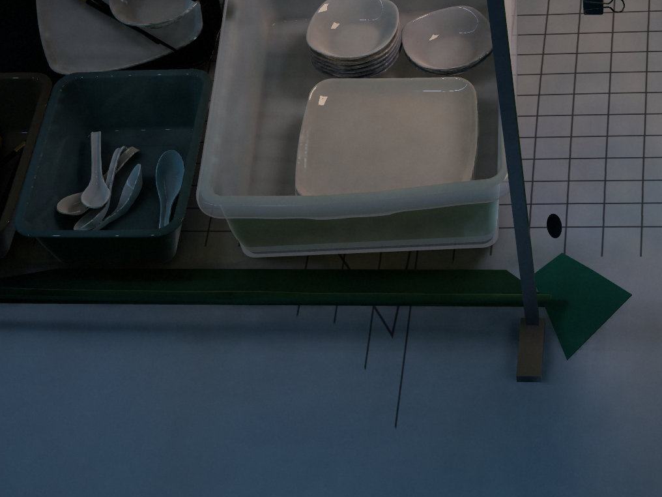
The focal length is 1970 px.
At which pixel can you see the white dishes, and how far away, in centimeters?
(363, 20), 278.5 centimeters

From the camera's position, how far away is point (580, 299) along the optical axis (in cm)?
246.6

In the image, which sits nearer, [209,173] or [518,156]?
[518,156]

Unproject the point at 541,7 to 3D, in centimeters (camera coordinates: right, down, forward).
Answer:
(30.1, -34.5, 281.9)

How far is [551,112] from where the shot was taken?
2683 mm

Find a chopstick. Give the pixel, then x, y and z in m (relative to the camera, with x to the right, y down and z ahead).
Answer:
(19, 148), at (-0.437, -0.140, 2.758)

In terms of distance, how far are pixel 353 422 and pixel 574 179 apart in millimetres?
467

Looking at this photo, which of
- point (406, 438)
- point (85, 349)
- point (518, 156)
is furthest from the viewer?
point (85, 349)

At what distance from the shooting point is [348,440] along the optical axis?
7.818 ft

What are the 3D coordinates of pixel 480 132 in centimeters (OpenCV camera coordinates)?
(20.3, -15.7, 266.8)

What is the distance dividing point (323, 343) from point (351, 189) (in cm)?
22.7

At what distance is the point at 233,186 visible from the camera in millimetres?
2591

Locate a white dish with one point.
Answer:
[447,33]

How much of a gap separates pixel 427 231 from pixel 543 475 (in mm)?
381

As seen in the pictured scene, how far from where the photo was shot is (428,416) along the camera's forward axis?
238.8cm

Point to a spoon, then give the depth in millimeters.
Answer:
[88, 223], 2630 millimeters

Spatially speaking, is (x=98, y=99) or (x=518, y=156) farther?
(x=98, y=99)

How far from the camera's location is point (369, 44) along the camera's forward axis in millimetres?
2753

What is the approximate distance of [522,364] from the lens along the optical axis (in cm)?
240.2

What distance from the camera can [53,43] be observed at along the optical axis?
2901 millimetres

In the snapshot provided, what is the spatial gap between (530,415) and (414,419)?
14.1 centimetres
